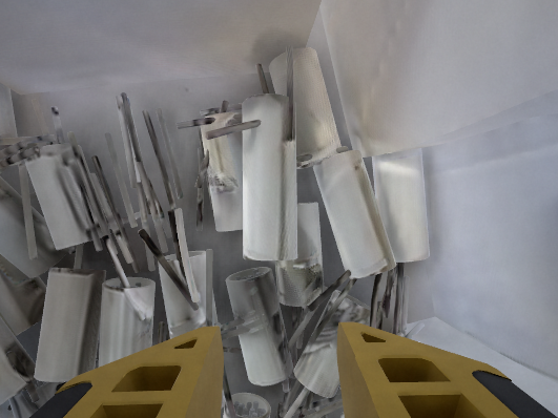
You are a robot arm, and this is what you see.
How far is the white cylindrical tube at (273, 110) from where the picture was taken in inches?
~4.8 inches.

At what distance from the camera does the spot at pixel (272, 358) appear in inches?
~5.4 inches.

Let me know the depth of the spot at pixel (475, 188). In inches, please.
~4.8 inches.

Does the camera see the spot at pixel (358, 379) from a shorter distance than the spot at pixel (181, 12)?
Yes.

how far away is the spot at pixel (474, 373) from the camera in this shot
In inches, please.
~2.5 inches.

